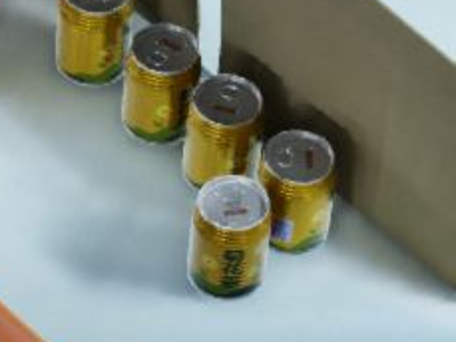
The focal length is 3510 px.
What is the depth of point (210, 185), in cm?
285.0
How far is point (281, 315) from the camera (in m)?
2.873
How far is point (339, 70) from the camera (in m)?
2.863
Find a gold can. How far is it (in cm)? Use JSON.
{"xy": [98, 42], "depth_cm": 299.5}
